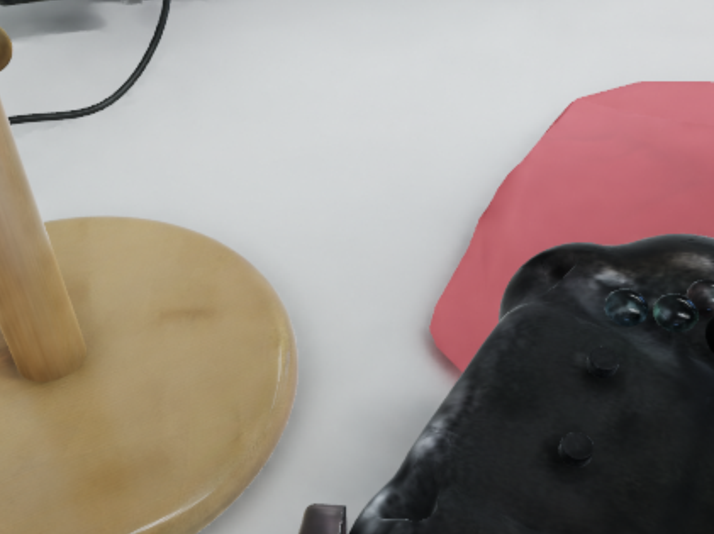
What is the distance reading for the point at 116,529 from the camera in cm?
25.4

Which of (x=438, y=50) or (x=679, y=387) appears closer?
(x=679, y=387)

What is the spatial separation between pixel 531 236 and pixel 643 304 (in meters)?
0.142

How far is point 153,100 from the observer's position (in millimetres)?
457

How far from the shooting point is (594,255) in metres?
0.197

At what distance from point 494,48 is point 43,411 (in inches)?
11.96

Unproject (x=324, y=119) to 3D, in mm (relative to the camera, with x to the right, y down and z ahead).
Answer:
(-15, -69, 438)

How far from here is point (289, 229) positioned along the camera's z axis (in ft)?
1.233

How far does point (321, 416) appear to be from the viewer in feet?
0.986

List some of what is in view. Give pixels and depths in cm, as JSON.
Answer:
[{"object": "wooden mug tree", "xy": [17, 395], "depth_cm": 29.3}]

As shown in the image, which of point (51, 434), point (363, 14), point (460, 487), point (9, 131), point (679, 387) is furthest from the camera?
point (363, 14)

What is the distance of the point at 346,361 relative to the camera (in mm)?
319

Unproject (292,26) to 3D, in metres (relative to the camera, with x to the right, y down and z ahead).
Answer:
(-0.035, -0.132, 0.511)

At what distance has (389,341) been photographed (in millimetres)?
325

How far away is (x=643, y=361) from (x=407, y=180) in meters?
0.232

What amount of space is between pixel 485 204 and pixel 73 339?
176 millimetres

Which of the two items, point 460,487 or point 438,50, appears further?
point 438,50

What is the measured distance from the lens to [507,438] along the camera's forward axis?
15.9cm
